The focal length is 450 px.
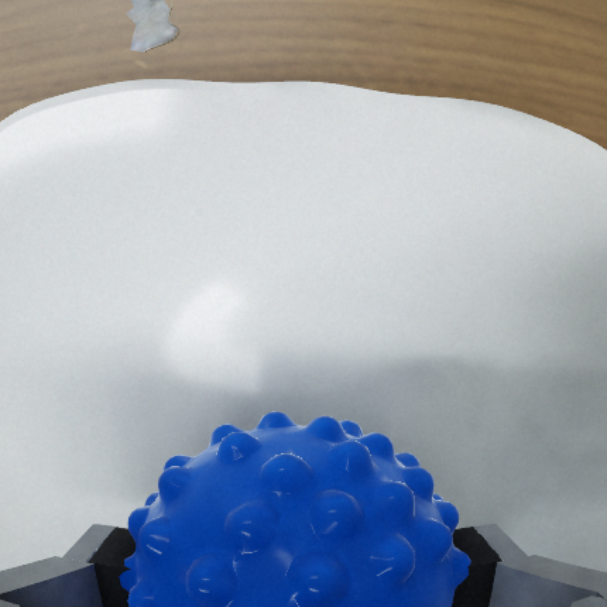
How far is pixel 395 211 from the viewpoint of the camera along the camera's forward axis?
0.116 m

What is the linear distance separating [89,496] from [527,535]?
135 mm

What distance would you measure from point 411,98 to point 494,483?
0.113 metres

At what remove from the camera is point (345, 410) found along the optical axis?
12.2cm

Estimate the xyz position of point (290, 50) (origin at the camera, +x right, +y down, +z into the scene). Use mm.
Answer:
(-5, -80, 128)

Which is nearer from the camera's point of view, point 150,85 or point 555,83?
point 150,85

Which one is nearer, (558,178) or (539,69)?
(558,178)

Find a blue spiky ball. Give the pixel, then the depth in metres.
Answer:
[301, 547], 0.052 metres

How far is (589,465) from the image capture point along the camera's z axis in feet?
0.377

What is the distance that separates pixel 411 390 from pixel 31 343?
0.354 feet

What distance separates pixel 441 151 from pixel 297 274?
5.0cm

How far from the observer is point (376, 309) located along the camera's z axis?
0.121 metres

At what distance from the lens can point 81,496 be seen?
118 mm

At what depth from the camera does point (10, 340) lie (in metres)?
0.111

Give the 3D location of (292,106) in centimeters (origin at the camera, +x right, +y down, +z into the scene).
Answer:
(-0.3, -5.0, 10.9)

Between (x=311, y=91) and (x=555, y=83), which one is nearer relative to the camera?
(x=311, y=91)

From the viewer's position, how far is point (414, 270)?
119 millimetres

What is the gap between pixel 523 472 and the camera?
0.394 feet
